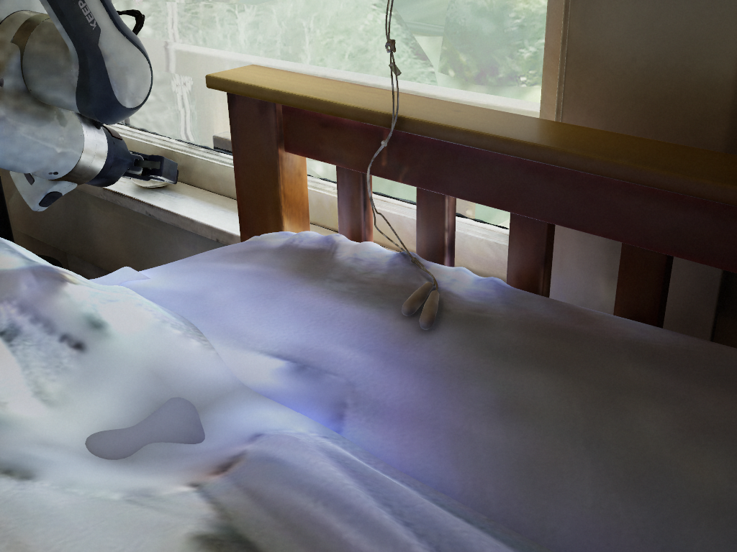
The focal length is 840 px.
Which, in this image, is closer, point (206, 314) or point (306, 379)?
point (306, 379)

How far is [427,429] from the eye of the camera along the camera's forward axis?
1.612ft

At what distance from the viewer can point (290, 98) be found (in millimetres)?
782

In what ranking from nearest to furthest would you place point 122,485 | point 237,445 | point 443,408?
point 122,485 < point 237,445 < point 443,408

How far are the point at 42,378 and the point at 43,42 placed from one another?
504 mm

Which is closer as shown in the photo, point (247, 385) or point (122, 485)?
point (122, 485)

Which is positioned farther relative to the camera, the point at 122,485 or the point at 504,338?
the point at 504,338

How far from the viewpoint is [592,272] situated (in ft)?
2.510

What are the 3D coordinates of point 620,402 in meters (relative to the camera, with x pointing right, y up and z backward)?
(0.151, -0.076, -0.507)

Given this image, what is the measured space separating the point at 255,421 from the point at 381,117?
1.060ft

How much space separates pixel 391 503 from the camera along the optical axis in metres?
0.401

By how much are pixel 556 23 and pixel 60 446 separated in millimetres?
557

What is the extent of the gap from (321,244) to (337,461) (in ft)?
1.156

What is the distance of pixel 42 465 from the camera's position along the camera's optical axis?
0.418m

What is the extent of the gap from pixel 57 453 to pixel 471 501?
21.9cm

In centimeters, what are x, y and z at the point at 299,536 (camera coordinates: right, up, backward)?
(-3.0, -11.3, -36.5)

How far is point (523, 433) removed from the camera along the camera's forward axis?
0.483 meters

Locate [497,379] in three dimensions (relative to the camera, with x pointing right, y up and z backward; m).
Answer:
(0.082, -0.066, -0.536)

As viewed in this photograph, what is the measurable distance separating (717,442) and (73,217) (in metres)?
1.120

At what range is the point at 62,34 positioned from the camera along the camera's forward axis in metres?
0.837

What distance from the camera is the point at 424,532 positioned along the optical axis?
38.1 centimetres

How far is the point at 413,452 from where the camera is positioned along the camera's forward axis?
0.473 m

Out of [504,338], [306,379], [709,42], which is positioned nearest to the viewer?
[306,379]
